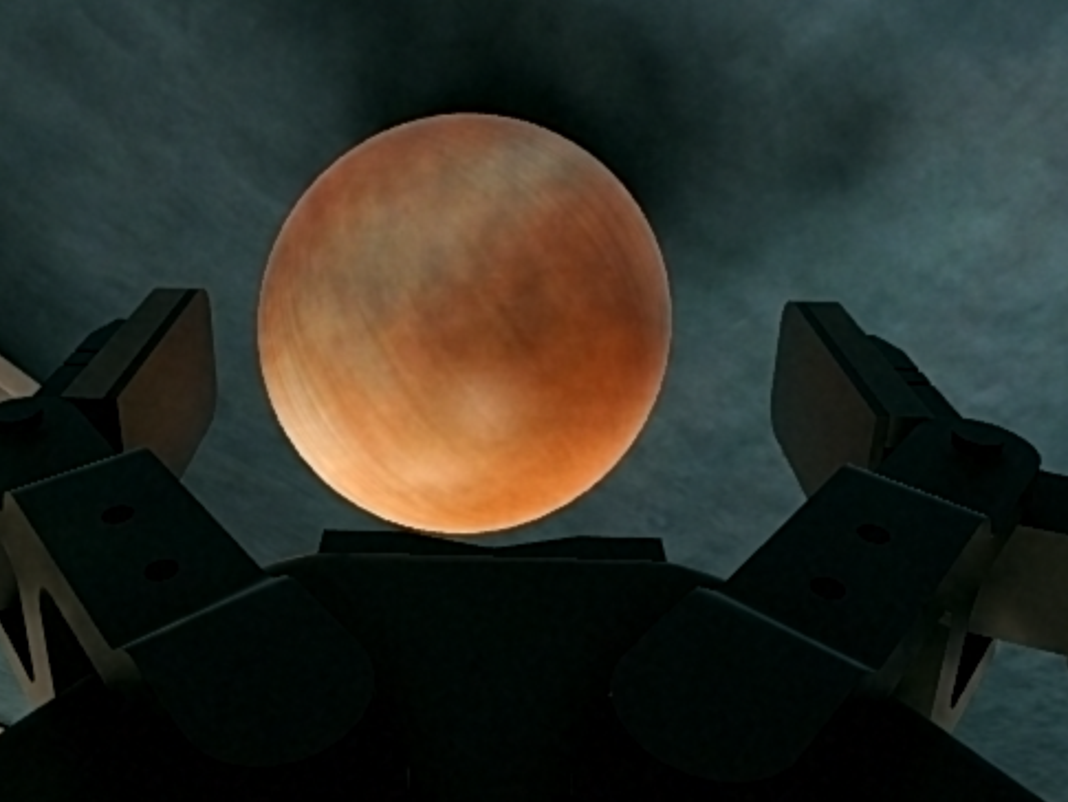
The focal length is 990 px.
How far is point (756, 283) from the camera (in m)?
0.174
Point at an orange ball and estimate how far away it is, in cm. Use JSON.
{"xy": [496, 320], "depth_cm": 12.0}
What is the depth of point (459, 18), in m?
0.154
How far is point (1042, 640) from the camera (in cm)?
10.1
